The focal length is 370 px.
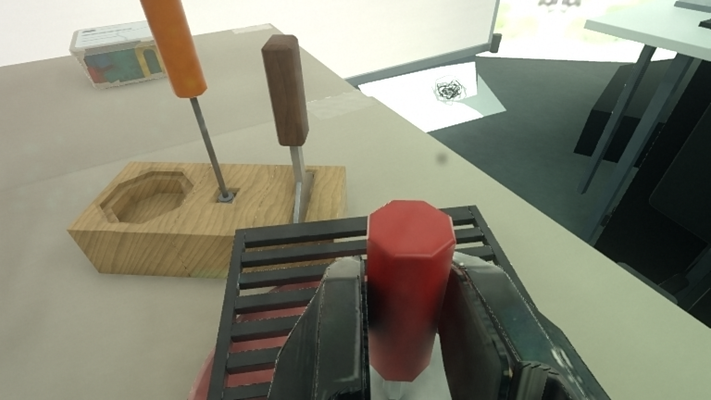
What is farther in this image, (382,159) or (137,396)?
(382,159)

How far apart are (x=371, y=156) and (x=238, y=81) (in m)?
0.255

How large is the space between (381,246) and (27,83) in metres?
0.651

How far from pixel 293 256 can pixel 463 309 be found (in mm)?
111

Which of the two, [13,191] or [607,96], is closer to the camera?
[13,191]

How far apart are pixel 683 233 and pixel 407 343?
1.286 meters

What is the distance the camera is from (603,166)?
162.5 cm

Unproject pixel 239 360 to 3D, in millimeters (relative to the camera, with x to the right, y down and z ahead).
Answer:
(-42, 57, 131)

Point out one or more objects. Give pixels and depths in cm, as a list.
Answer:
- scraper (291,112): 18.8 cm
- grate (263,239): 17.8 cm

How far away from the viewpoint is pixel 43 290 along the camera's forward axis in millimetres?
239

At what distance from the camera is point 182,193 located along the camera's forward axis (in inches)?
10.78

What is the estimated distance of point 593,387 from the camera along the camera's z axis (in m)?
0.055

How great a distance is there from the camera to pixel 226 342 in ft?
0.449

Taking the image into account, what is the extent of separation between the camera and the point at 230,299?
0.151 meters

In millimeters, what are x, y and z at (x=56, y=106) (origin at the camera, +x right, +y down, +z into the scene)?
(-364, -113, 446)

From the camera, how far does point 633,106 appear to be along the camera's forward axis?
1574mm

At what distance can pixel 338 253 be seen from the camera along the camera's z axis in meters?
0.172

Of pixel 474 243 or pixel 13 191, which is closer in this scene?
pixel 474 243
